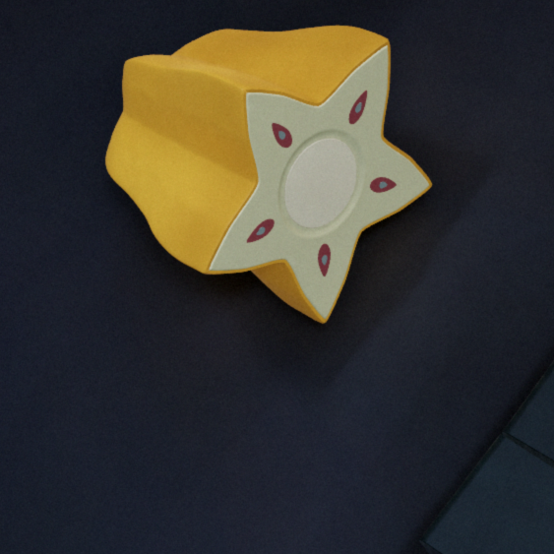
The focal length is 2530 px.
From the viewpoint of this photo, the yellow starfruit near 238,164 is 17.0 inches away.
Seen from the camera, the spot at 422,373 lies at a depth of 17.6 inches.
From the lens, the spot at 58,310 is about 18.8 inches away.
